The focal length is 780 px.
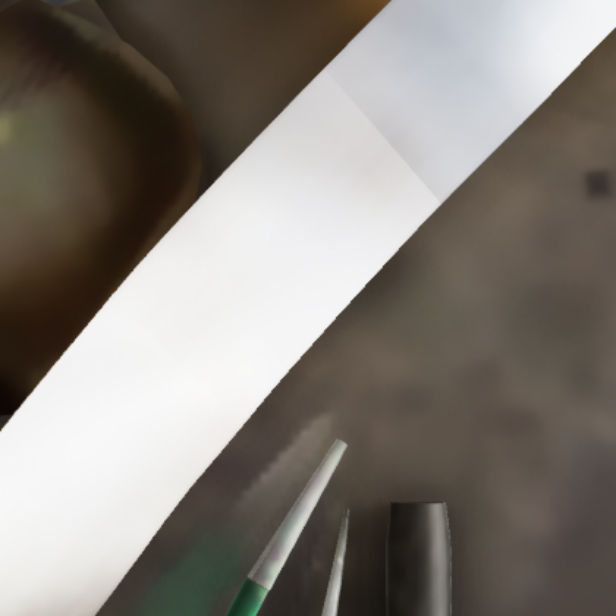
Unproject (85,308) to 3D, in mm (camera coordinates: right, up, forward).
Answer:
(-34, 0, 120)

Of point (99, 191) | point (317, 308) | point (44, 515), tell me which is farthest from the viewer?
point (99, 191)

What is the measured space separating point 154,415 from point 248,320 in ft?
0.055

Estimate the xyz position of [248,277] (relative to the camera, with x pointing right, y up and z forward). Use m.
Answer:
(-0.007, 0.004, 0.097)

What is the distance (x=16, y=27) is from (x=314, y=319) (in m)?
0.072

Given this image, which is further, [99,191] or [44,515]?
[99,191]

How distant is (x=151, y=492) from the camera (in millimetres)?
90

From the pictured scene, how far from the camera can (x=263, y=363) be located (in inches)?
3.86

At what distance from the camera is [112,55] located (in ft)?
0.417

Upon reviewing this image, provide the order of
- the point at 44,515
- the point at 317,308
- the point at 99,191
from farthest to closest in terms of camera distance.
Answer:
the point at 99,191 → the point at 317,308 → the point at 44,515

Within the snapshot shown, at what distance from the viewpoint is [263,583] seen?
111mm

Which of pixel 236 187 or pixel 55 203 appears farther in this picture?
pixel 55 203

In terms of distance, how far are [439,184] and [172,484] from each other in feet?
0.172

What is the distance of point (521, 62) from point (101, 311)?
0.209 ft

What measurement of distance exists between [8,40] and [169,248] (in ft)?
0.198

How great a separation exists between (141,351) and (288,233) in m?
0.024

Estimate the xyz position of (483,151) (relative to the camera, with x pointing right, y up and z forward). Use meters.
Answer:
(0.023, 0.020, 0.107)

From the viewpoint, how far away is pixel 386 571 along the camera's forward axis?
0.379 feet

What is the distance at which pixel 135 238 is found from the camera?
0.400 feet

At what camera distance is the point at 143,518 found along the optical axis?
89 mm

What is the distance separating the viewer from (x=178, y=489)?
0.093 metres

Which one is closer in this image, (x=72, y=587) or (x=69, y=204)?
(x=72, y=587)

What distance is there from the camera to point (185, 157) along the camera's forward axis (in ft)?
0.406
